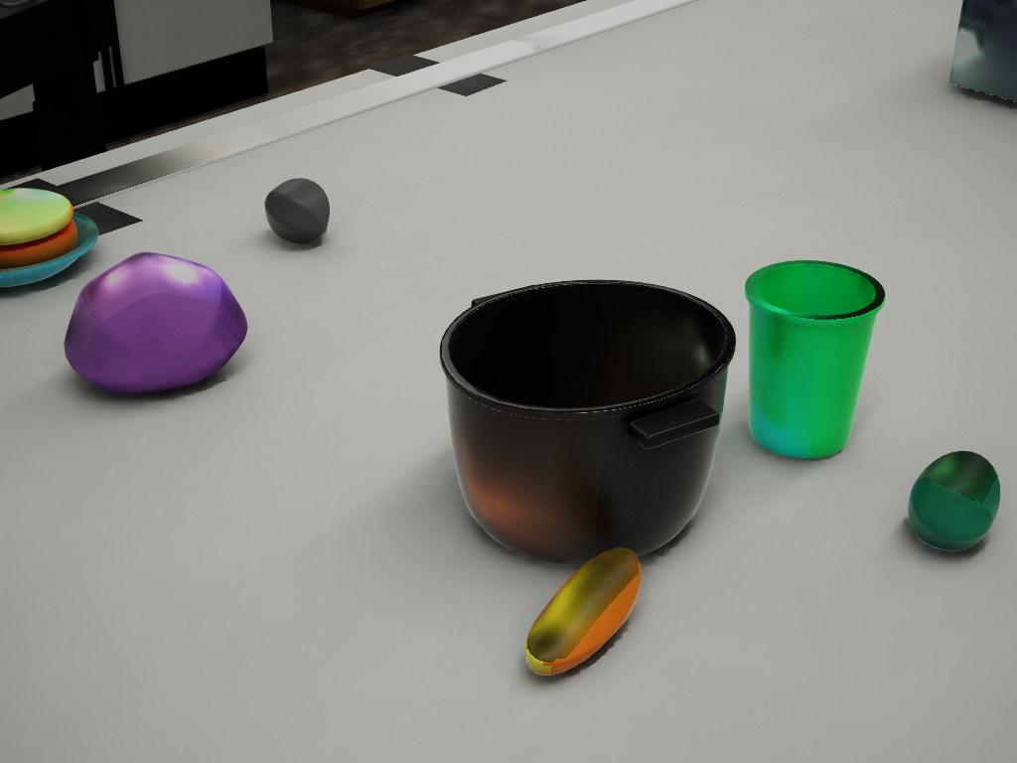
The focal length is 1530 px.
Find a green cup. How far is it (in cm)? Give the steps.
Pixel: (800, 324)
Endpoints: (814, 260), (814, 457)
Span in the image = 457 - 260 = 197 px
Real span ≈ 9.0 cm
Depth = focal length * real span / span in the image = 1530 * 9.0 / 197 = 69.9 cm
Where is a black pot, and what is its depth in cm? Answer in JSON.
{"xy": [552, 400], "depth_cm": 69.4}
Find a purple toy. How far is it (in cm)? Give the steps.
Pixel: (197, 318)
Endpoints: (76, 371), (225, 282)
Span in the image = sqrt((225 - 76)^2 + (371 - 282)^2) = 174 px
Real span ≈ 8.1 cm
Depth = focal length * real span / span in the image = 1530 * 8.1 / 174 = 71.2 cm
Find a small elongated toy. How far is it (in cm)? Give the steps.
Pixel: (589, 617)
Endpoints: (560, 588), (609, 638)
Span in the image = sqrt((609 - 560)^2 + (638 - 588)^2) = 70 px
Real span ≈ 2.7 cm
Depth = focal length * real span / span in the image = 1530 * 2.7 / 70 = 59.0 cm
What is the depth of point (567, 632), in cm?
55.8
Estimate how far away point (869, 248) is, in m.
0.91
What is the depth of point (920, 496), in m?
0.63
